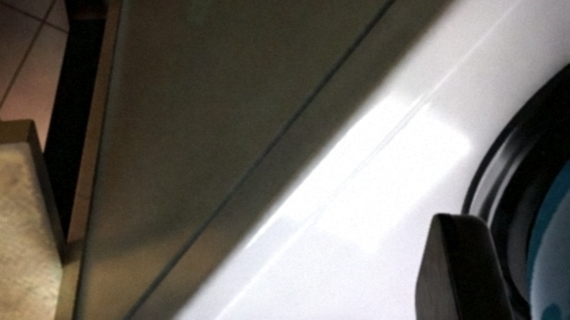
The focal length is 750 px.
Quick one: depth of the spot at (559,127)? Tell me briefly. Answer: Seen from the camera, the spot at (559,127) lies at a depth of 325 mm.
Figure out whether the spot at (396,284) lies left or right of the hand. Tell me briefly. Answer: From the hand's current position, the spot at (396,284) is to the right.
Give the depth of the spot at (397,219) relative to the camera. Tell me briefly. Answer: The spot at (397,219) sits 344 mm from the camera.
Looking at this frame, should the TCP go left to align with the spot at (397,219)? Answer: Nope
